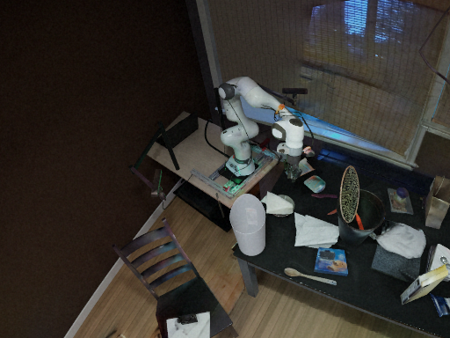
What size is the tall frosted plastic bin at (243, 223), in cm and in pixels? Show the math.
Real size ≈ 36.5 cm
Edges: (247, 193), (247, 255)
Apparent size = 255 - 193 = 62 px
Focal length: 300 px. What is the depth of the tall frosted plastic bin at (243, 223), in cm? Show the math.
Depth = focal length × real size / apparent size = 300 × 36.5 / 62 = 176.6 cm
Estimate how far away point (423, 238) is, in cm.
160.1
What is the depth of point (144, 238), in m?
1.65
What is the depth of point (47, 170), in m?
1.65
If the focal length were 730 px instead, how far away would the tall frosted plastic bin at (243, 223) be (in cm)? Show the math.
Depth = focal length × real size / apparent size = 730 × 36.5 / 62 = 429.8 cm
